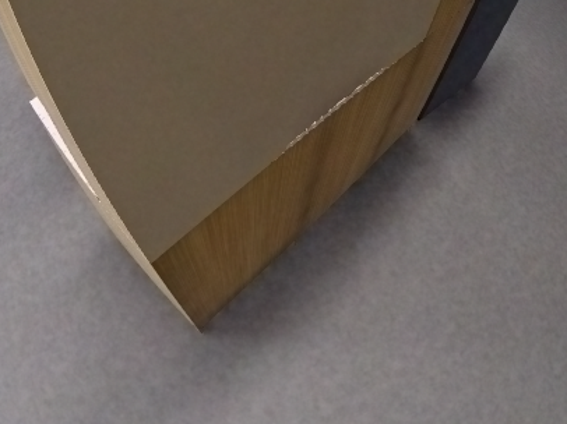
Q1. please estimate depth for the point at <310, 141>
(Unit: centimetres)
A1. 68.5 centimetres.

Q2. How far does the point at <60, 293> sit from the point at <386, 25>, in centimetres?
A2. 109.5 centimetres.

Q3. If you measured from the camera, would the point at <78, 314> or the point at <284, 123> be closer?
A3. The point at <284, 123>.

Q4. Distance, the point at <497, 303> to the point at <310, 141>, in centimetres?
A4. 88.4 centimetres.

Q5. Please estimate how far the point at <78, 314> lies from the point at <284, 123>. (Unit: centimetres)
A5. 88.2 centimetres.

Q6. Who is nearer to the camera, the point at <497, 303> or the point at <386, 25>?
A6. The point at <386, 25>.

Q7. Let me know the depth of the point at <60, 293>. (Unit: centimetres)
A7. 108.4 centimetres.

